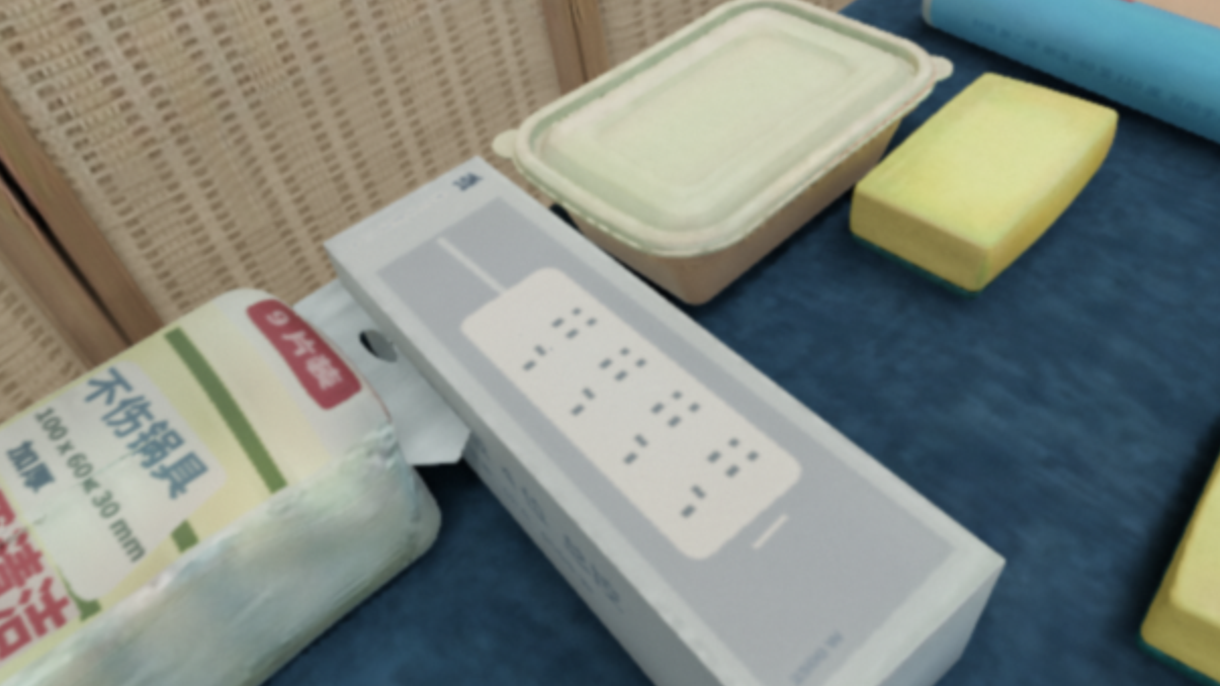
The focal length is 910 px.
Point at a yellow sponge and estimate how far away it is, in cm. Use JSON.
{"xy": [998, 193], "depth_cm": 37.7}
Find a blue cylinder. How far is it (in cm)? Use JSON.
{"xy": [1040, 17], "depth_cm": 46.8}
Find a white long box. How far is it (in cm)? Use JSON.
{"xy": [662, 432], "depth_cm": 27.9}
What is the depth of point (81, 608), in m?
0.260
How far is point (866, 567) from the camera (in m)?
0.240
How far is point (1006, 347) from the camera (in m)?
0.367
